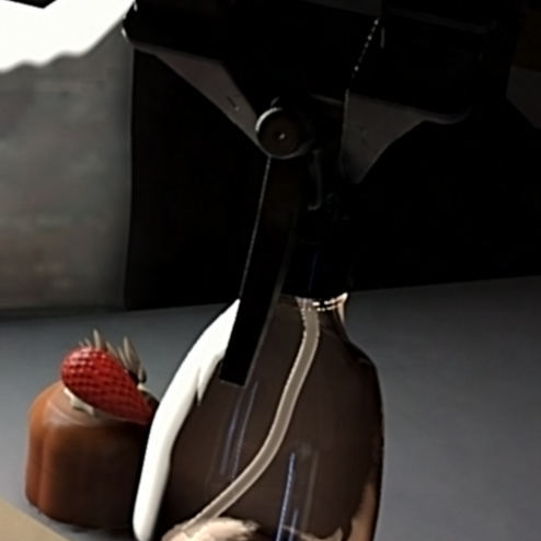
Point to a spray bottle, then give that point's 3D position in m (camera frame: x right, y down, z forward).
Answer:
(286, 522), at (0.005, 0.075, 0.437)

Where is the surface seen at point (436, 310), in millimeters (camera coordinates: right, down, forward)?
(91, 22, 823)

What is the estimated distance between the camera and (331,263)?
0.43m

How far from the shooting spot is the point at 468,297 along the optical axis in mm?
847

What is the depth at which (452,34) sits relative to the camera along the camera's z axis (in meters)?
0.36

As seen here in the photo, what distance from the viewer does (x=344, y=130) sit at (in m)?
0.38

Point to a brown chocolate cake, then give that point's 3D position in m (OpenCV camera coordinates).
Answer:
[99,485], at (-0.066, 0.083, 0.565)

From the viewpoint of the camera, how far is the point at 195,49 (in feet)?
1.20

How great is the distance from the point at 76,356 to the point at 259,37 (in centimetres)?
21.4

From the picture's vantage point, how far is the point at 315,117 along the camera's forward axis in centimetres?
38.1

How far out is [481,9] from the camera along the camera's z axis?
0.34 meters

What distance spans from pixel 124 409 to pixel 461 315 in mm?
310

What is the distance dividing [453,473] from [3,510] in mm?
396

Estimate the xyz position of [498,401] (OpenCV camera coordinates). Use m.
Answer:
(0.112, 0.065, 0.735)

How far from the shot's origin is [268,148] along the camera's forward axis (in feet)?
1.22
